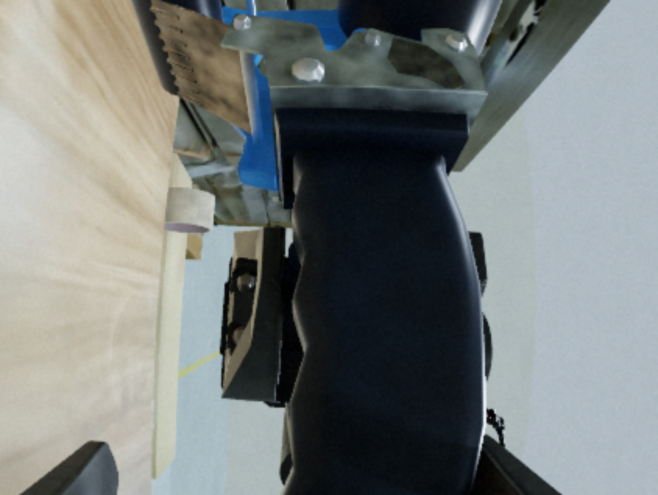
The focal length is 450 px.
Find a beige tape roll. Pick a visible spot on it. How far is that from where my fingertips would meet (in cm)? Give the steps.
Where the fingertips would meet: pixel (288, 464), depth ≈ 9.5 cm
Beige tape roll: pixel (180, 210), depth ≈ 58.2 cm
Ahead = object depth - fingertip depth = 58.2 - 9.5 = 48.7 cm
Right of the fingertips ≈ -13.2 cm
Down from the fingertips ≈ -9.5 cm
Straight-line distance = √(ahead² + right² + down²) = √(48.7² + (-13.2)² + (-9.5)²) = 51.3 cm
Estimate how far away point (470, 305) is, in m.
0.092
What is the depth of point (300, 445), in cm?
8.5
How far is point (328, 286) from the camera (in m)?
0.095
